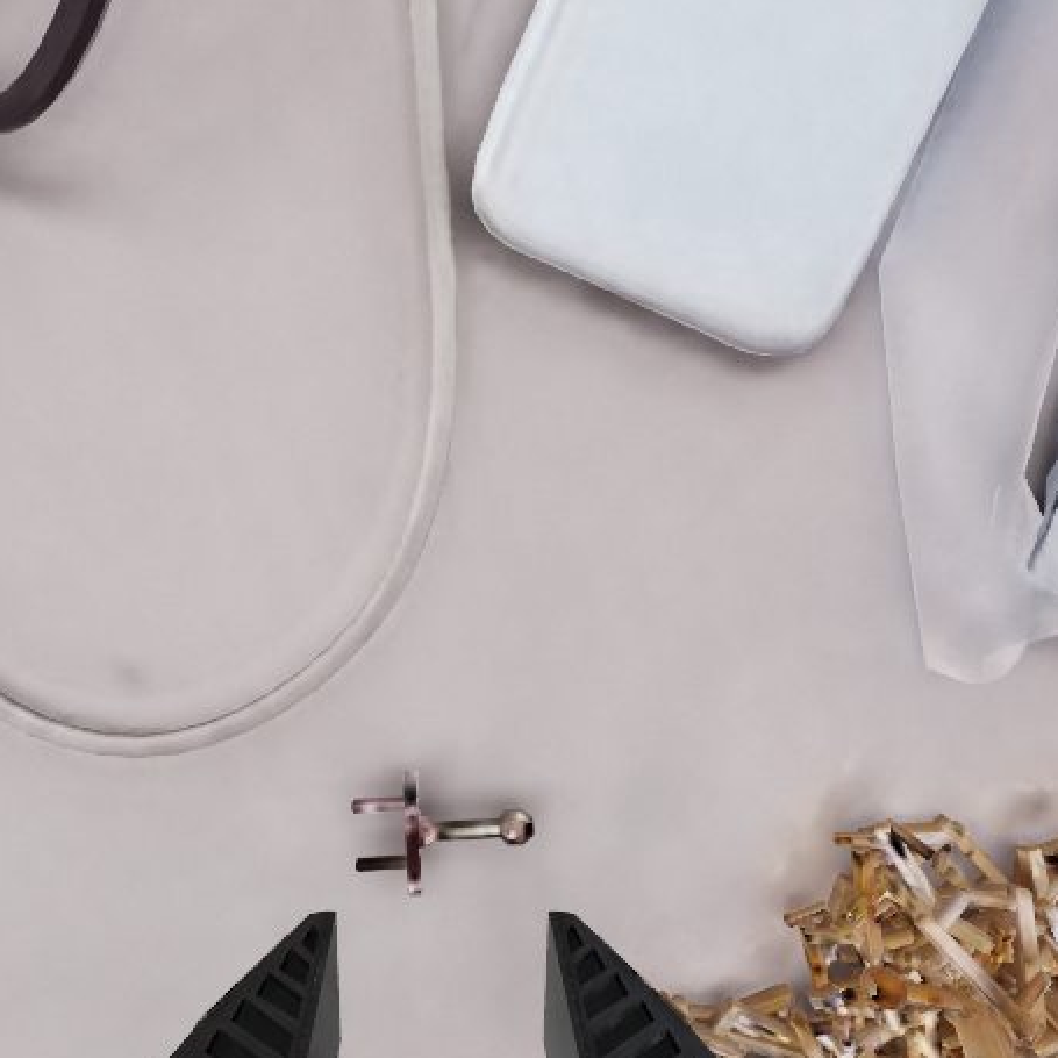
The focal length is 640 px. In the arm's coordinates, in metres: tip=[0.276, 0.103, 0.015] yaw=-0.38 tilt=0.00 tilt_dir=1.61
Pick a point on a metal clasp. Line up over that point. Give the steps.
Metal clasp: pixel (515, 833)
Spot straight below the gripper: (441, 838)
Offset right in the image ≈ 0.016 m
Offset up in the image ≈ 0.002 m
Image right, in the arm's axes = (cos(yaw), sin(yaw)) = (cos(-0.38), sin(-0.38)) = (0.929, -0.371)
Image up, in the arm's axes = (-sin(yaw), cos(yaw)) = (0.371, 0.929)
Move = offset right × image right + offset up × image up = 0.016 × (0.929, -0.371) + 0.002 × (0.371, 0.929) = (0.016, -0.004) m
Target = tip + move = (0.276, 0.103) + (0.016, -0.004) = (0.292, 0.099) m
Distance to move = √(0.016² + (-0.004)²) = 0.016 m
Lined up before the move (within 0.02 m)? 0.016 < 0.02, so yes
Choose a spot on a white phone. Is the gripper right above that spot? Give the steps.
White phone: pixel (742, 82)
Spot straight below the gripper: (441, 838)
Offset right in the image ≈ 0.051 m
Offset up in the image ≈ 0.151 m
Image right, in the arm's axes = (cos(yaw), sin(yaw)) = (cos(-0.38), sin(-0.38)) = (0.929, -0.371)
Image up, in the arm's axes = (-sin(yaw), cos(yaw)) = (0.371, 0.929)
Move = offset right × image right + offset up × image up = 0.051 × (0.929, -0.371) + 0.151 × (0.371, 0.929) = (0.103, 0.121) m
Target = tip + move = (0.276, 0.103) + (0.103, 0.121) = (0.379, 0.224) m
Distance to move = √(0.103² + 0.121²) = 0.159 m
Lined up (within 0.02 m)? 0.159 ≥ 0.02, so no
